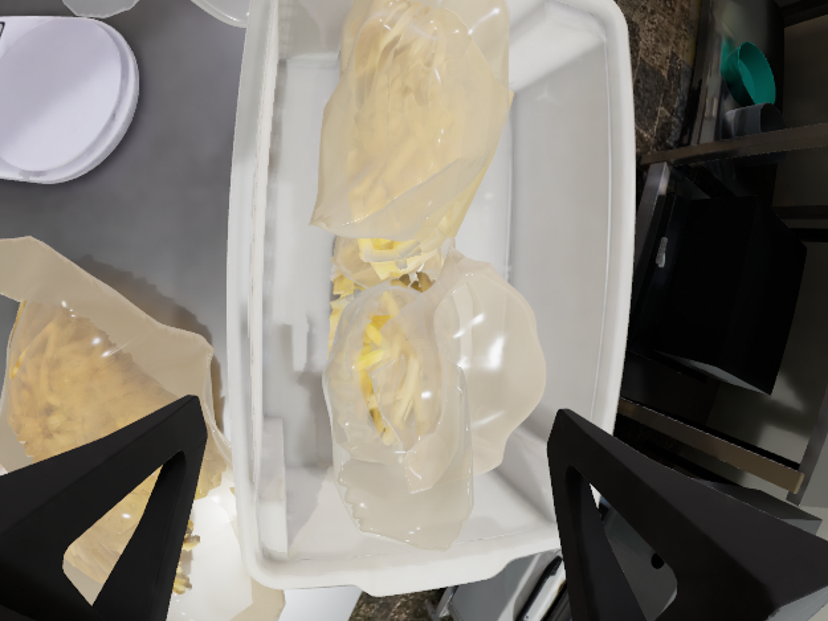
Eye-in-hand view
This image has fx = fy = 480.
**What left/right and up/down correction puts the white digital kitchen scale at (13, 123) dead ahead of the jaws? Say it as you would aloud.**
Left: three hundred nineteen millimetres, up: seventy-eight millimetres

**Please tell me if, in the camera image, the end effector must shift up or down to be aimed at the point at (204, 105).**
Up

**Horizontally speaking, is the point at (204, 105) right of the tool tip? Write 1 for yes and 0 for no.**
0

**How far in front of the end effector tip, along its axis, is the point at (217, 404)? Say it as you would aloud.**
Two hundred twenty-eight millimetres

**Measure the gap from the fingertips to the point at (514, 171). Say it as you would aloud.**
Three hundred eighty-nine millimetres

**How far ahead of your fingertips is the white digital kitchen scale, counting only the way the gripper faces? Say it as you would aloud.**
Two hundred forty-one millimetres

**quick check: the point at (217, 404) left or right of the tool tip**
Left

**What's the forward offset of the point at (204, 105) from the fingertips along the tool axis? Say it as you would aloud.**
Three hundred twenty-three millimetres

